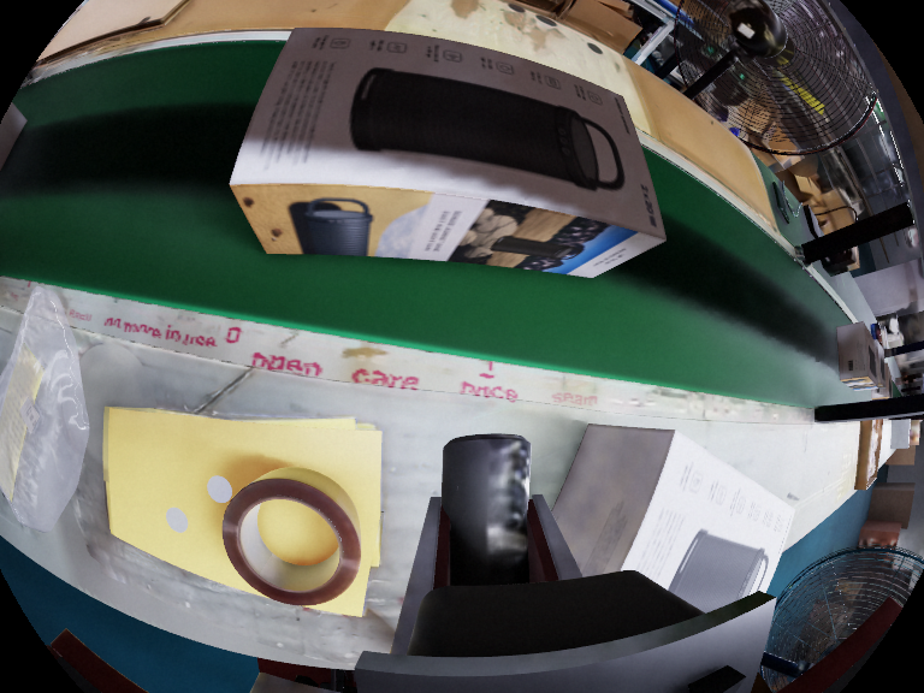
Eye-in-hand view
need to line up on the speaker box at pixel <467, 140>, how much each way
(1) left by 0 inches and up by 7 inches (2) left by 0 inches and down by 7 inches
1
Can you confirm the clear plastic bag at pixel <70, 415> lies to the right of the end effector?
(1) No (2) Yes
1
Along the gripper's pointing direction, how far is the fingertip plane from the speaker box at pixel <467, 140>?
(1) 11 inches (2) 6 inches (3) 3 inches
2
Depth estimate for the clear plastic bag at pixel <70, 415>, please.
(1) 2 inches (2) 7 inches (3) 4 inches
2
